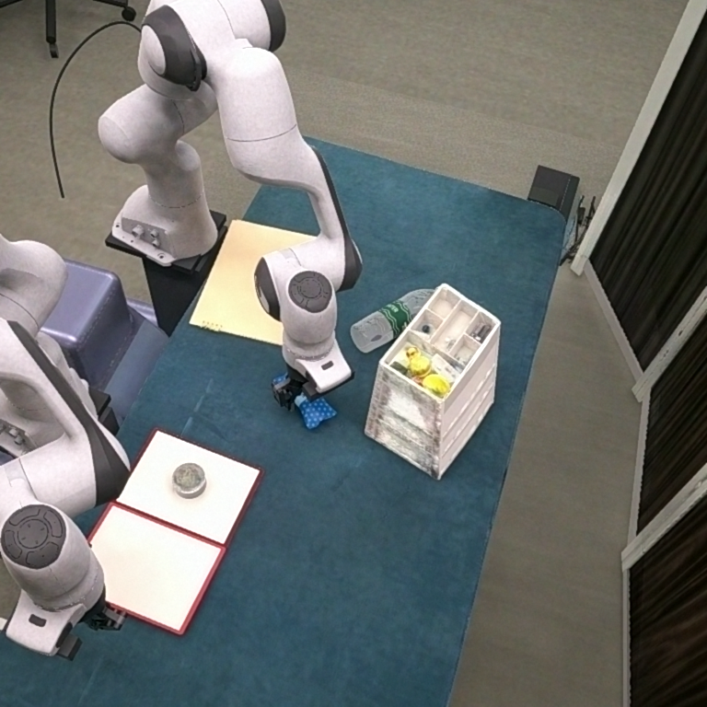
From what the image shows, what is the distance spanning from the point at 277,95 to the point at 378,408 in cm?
56.1

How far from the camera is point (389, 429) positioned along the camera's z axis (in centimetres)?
145.1

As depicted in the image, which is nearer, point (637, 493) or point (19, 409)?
point (19, 409)

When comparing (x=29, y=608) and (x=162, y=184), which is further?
(x=162, y=184)

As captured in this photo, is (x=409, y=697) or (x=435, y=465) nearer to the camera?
(x=409, y=697)

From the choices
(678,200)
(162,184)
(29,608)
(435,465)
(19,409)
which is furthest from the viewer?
(678,200)

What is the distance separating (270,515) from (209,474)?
13.5 centimetres

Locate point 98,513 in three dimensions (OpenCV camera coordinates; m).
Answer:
(-0.442, 0.277, 1.404)

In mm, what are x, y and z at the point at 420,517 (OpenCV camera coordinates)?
(118, 291, 1434)

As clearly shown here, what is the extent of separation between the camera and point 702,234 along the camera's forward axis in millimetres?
2045

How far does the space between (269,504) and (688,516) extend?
97.9 centimetres

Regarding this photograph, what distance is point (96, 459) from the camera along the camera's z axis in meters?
0.979

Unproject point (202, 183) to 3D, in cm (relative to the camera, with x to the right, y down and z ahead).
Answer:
(-30.3, -34.0, 162.3)

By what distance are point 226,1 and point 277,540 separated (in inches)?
33.80

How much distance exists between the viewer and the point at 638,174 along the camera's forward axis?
230.7cm

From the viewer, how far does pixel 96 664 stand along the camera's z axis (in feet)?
4.156

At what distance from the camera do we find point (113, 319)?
5.550 feet

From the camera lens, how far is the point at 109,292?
1648 millimetres

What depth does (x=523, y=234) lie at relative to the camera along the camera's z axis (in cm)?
182.9

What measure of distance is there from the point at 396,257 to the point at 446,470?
515mm

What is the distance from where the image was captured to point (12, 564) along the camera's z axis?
881 millimetres

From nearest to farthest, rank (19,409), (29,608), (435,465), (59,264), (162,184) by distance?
(29,608) → (59,264) → (19,409) → (435,465) → (162,184)

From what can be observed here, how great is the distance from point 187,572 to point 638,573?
4.078ft
